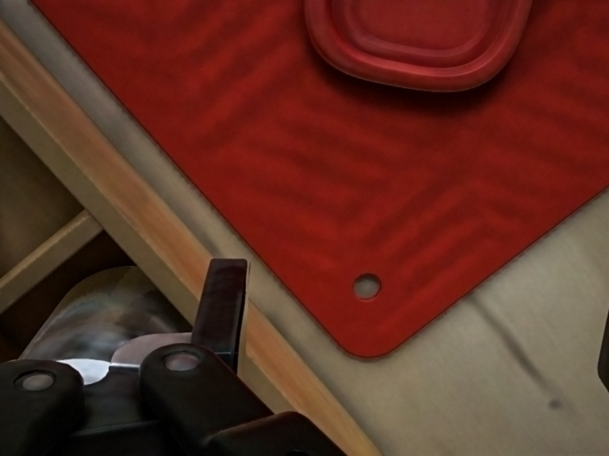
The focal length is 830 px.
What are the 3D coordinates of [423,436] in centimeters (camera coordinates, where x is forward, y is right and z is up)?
(29.8, 4.3, -7.5)

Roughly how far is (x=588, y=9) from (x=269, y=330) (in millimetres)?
144

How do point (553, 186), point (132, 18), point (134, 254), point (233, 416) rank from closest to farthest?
point (233, 416) → point (134, 254) → point (132, 18) → point (553, 186)

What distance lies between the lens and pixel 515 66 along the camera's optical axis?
0.263 meters

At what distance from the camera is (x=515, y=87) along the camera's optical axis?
0.265 metres

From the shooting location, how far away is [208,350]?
0.382 feet

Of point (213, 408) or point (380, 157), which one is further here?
point (380, 157)

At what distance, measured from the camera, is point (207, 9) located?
0.253m

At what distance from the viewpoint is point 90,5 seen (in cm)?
25.1

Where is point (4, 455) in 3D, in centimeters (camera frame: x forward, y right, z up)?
(9.2, -3.4, -2.5)

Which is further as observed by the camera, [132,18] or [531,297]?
[531,297]

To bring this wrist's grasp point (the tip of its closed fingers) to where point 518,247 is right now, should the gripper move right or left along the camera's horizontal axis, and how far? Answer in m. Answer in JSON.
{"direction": "right", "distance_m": 0.048}

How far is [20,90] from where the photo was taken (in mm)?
217

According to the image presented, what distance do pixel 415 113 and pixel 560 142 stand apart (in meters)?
0.049

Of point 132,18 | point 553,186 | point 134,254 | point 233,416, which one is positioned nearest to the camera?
point 233,416

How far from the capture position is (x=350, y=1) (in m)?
0.247

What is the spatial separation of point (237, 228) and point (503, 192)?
0.088 metres

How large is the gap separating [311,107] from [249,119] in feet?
0.065

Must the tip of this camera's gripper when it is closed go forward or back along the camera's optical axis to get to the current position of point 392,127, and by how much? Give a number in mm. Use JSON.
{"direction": "forward", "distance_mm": 97}

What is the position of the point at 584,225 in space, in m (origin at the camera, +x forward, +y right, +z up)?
(0.282, 0.095, 0.001)

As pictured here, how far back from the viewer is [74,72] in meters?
0.259

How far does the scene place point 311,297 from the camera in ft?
0.915

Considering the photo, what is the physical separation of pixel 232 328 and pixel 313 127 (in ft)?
0.474

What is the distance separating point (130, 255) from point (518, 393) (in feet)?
0.499

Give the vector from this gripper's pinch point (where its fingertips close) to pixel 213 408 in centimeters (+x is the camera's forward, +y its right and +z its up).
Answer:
(-6.6, -3.5, -0.8)

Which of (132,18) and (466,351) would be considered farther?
(466,351)

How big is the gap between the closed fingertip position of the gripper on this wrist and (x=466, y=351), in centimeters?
13.0
